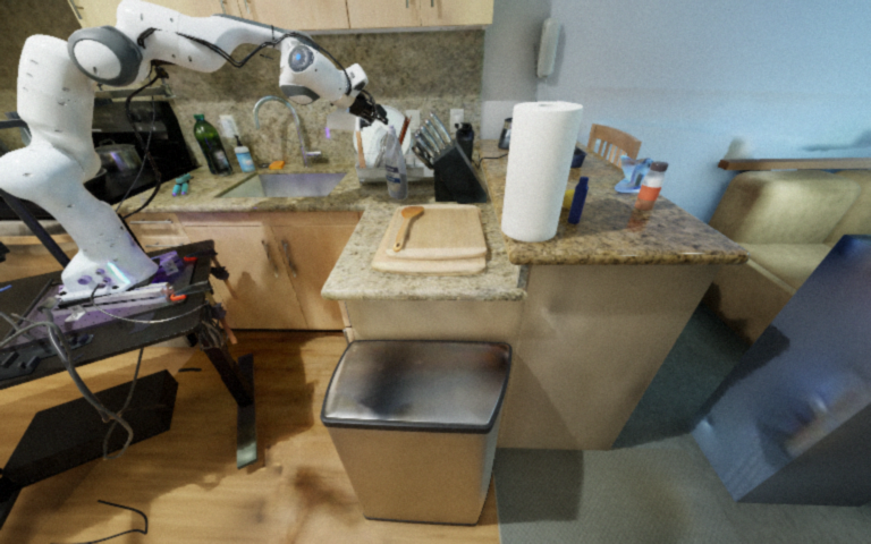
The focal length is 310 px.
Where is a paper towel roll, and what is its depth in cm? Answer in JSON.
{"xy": [537, 173], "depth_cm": 63.7}
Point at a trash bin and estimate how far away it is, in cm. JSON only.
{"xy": [434, 465], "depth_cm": 81.2}
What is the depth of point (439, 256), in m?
0.845
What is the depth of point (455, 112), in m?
1.585
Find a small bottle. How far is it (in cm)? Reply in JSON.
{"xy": [658, 172], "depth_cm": 80.3}
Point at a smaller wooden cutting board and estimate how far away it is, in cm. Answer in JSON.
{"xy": [442, 229], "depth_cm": 97.2}
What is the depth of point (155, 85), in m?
1.574
